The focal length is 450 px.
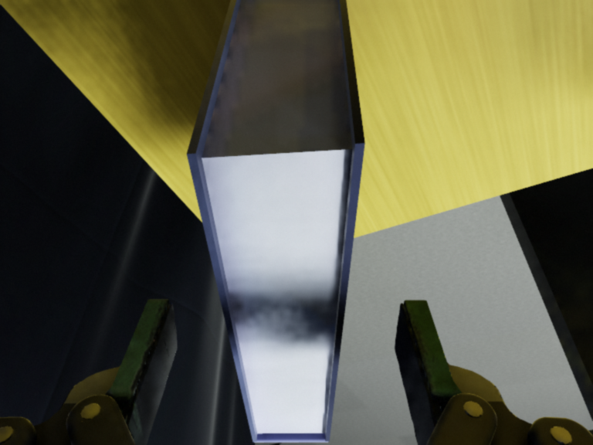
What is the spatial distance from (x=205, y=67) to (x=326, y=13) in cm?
22.4

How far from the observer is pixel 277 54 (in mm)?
122

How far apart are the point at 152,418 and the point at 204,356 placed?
1.121m

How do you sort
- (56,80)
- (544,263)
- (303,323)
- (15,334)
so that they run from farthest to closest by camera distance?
(56,80) > (15,334) > (544,263) > (303,323)

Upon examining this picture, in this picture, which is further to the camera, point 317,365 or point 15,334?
point 15,334

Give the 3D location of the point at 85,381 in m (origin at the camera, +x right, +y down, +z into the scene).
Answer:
(-0.058, 0.044, 0.124)

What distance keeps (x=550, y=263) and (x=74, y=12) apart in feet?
1.804

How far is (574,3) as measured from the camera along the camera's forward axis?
0.300 meters

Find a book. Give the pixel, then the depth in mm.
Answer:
(267, 192), 102 mm

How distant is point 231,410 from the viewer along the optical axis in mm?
1339

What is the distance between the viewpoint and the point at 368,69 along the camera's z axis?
33.8cm

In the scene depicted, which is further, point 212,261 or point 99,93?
point 99,93

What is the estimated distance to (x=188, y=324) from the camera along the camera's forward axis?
3.821ft

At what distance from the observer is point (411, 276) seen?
1790 millimetres

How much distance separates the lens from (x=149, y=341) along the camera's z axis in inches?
5.20

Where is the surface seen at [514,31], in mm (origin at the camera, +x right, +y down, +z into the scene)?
(153, -134, 314)

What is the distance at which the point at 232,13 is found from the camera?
13.3 cm

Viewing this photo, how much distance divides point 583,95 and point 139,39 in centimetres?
33.9
